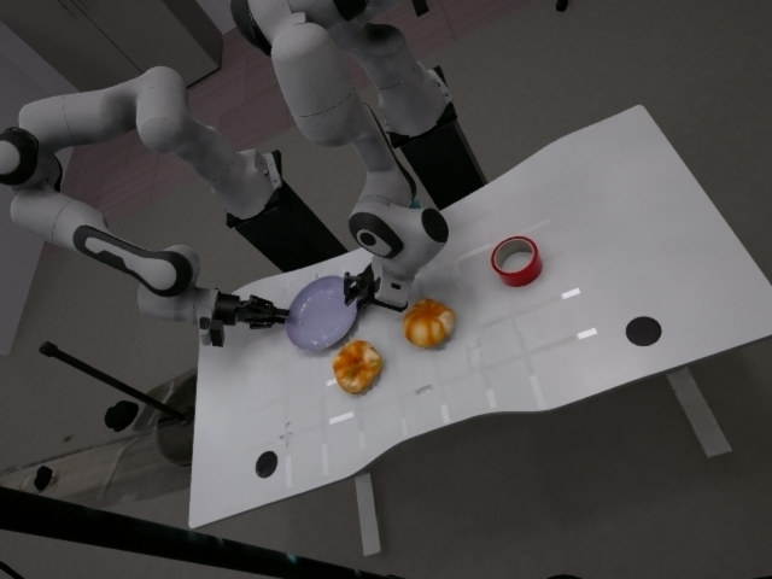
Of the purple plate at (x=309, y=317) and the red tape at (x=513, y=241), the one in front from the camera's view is the red tape.
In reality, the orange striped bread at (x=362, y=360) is 0.10m wide.
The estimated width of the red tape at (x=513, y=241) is 0.09m.
